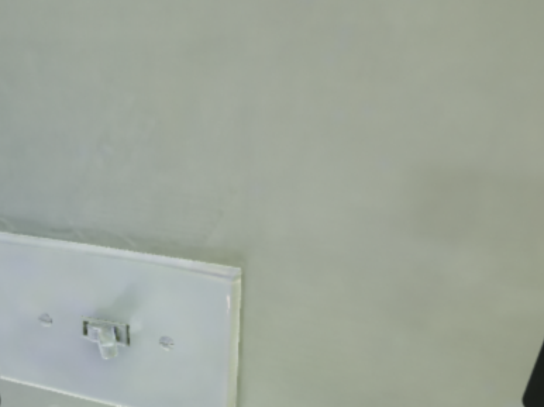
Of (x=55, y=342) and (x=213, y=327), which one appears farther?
(x=55, y=342)

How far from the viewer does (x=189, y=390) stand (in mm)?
192

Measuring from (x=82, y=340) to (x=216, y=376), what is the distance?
6.6cm

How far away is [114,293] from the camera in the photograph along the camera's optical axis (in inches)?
7.37

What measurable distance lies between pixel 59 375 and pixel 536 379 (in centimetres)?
20.4

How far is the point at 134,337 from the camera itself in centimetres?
19.3

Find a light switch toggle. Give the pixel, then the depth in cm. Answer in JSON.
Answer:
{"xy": [107, 342], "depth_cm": 18.2}

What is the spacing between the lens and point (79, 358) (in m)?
0.20

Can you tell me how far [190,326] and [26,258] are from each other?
3.15 inches

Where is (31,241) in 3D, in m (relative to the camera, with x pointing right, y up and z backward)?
(-0.106, -0.017, -0.188)

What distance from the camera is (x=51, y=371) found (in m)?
0.21

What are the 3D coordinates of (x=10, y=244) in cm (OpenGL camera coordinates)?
(-11.7, -1.8, -18.9)

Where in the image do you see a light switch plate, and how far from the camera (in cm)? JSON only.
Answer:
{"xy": [106, 286], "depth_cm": 18.7}

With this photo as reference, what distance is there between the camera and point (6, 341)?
20.6cm

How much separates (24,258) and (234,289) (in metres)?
0.10

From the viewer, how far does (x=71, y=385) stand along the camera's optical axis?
0.20 m

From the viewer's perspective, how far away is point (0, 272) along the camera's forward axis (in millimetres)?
194
